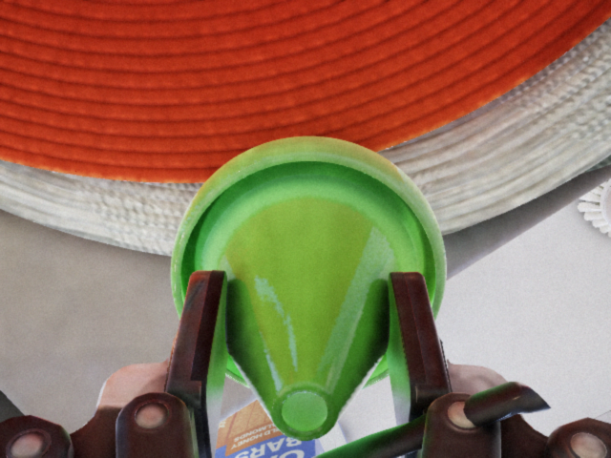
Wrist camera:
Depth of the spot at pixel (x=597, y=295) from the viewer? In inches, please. about 23 inches
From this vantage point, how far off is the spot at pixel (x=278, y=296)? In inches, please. about 6 inches
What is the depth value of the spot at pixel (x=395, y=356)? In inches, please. about 6 inches
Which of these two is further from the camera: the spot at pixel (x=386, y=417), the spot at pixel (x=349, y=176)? the spot at pixel (x=386, y=417)
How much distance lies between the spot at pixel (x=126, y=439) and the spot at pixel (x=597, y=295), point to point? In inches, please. about 21 inches
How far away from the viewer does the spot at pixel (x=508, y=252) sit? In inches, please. about 23 inches
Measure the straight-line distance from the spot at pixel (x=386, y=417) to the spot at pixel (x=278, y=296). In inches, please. about 20 inches
